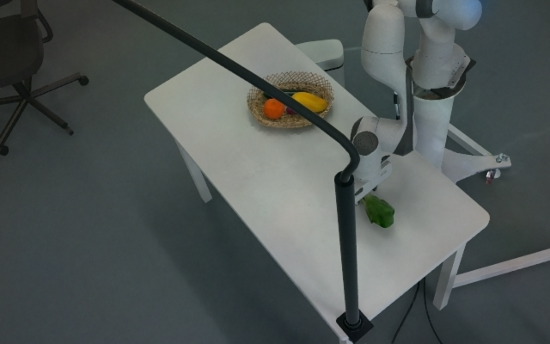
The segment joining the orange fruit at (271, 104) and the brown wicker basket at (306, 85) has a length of 0.5 ft.
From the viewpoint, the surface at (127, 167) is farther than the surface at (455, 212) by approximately 4.0 ft.
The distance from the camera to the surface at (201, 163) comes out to 6.6 ft.
